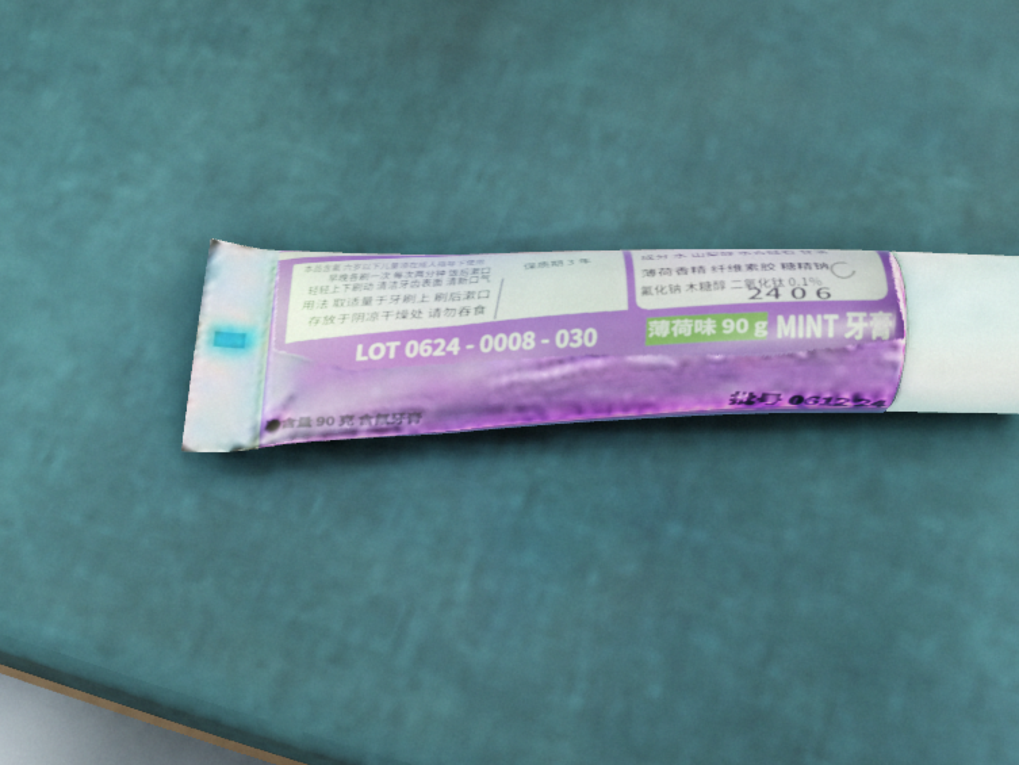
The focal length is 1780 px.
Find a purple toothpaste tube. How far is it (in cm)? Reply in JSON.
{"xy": [391, 378], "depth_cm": 33.8}
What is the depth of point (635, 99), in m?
0.401
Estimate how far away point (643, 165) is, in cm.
39.1
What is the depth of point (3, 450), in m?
0.342
